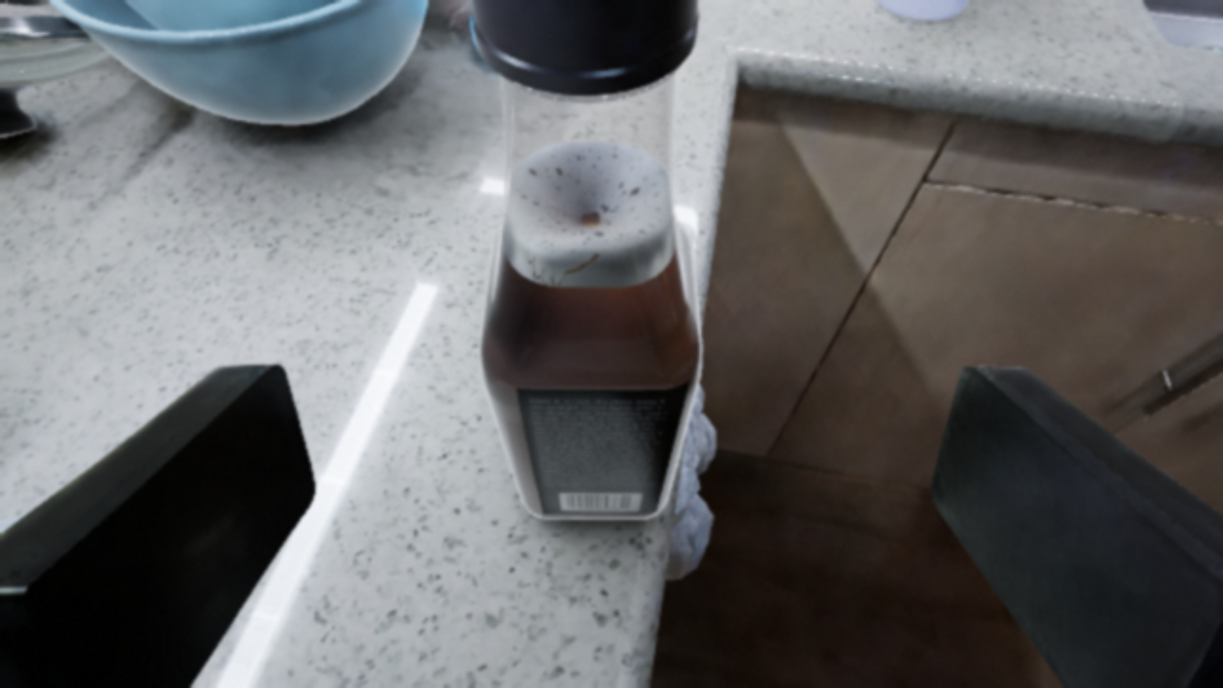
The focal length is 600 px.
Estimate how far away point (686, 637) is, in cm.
101.8
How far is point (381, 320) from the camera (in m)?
0.320
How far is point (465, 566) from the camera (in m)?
0.250
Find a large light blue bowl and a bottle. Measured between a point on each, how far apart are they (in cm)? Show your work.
Large light blue bowl: pixel (241, 81), depth ≈ 32.4 cm
Bottle: pixel (579, 388), depth ≈ 16.3 cm
Difference in the image plane ≈ 24.5 cm
Depth difference = 32.4 − 16.3 = 16.1 cm
Total distance = √(difference in the image plane² + depth difference²) = √(24.5² + 16.1²) = 29.3 cm
